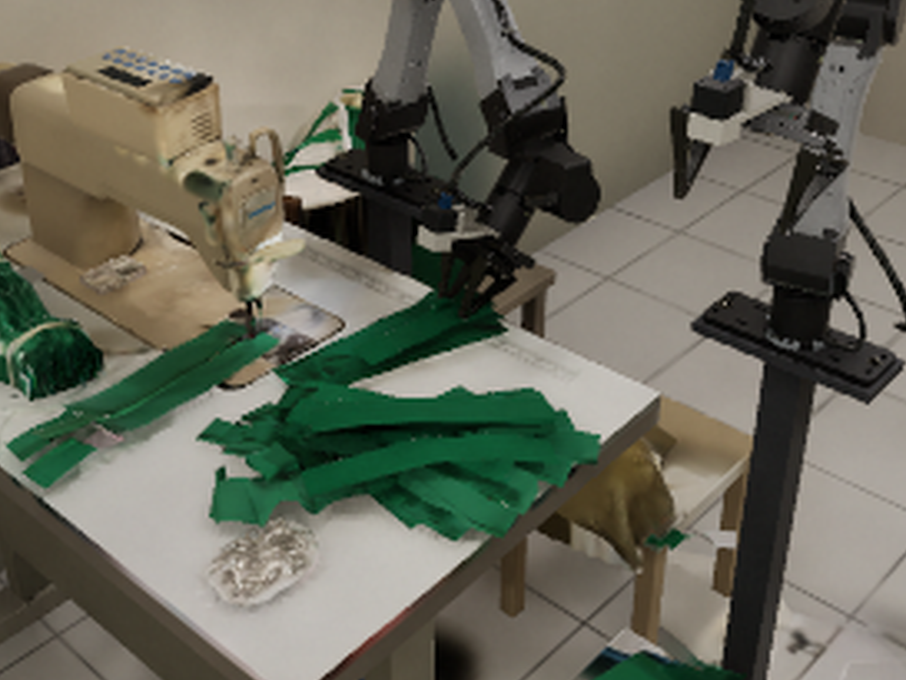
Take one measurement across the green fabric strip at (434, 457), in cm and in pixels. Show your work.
Actual span ≈ 25.0 cm
Edge pixels: (302, 475), (550, 442)
Span in pixels = √((550 − 302)² + (475 − 442)²) = 250 px
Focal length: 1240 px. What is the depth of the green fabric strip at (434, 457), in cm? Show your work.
Depth = focal length × actual span / span in pixels = 1240 × 25.0 / 250 = 124.0 cm
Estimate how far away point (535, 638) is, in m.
2.001
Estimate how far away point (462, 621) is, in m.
2.038
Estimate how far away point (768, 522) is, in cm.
147.0
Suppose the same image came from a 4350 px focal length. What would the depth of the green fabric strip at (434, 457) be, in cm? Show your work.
Depth = focal length × actual span / span in pixels = 4350 × 25.0 / 250 = 435.0 cm
